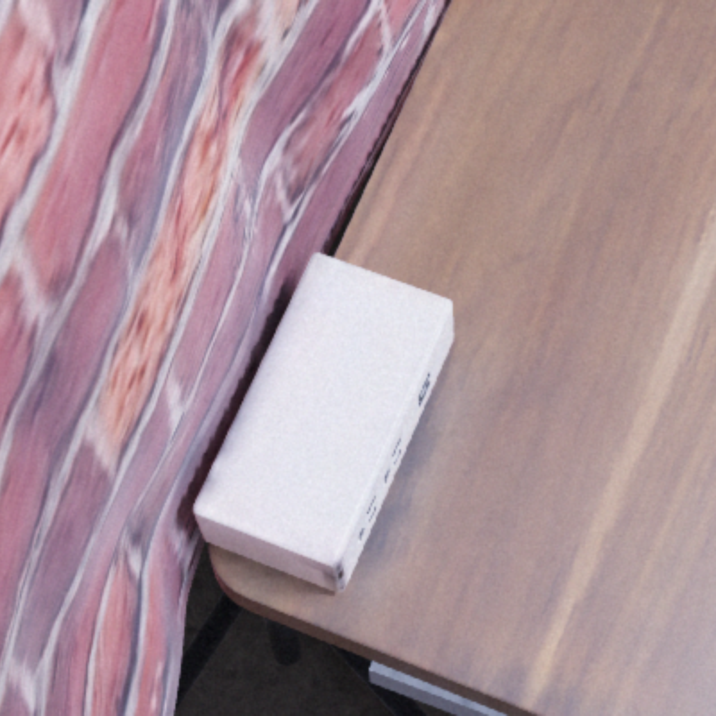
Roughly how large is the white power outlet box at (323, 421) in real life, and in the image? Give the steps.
True size ≈ 14.4 cm
Endpoints: (262, 563), (386, 277)
Apparent size = √((386 − 262)² + (563 − 277)²) = 312 px
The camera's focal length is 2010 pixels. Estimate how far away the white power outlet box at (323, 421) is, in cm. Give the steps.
Depth = focal length × true size / apparent size = 2010 × 14.4 / 312 = 92.8 cm
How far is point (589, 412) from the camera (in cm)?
96.3
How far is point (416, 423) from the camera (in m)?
0.951
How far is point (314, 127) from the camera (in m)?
0.921
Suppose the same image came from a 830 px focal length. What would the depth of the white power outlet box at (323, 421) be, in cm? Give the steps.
Depth = focal length × true size / apparent size = 830 × 14.4 / 312 = 38.3 cm
